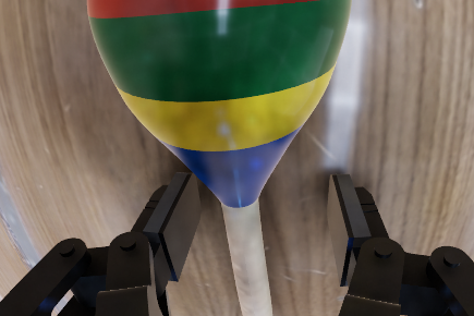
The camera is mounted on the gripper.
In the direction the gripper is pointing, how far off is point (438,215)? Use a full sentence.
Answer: Moving straight along its axis, the tool tip reaches the level of point (438,215) after 0.3 inches.
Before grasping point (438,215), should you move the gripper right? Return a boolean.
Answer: true
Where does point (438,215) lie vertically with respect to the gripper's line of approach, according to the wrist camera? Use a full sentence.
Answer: The vertical component of point (438,215)'s offset from the gripper axis, in the wrist image, is 0.7 inches down.
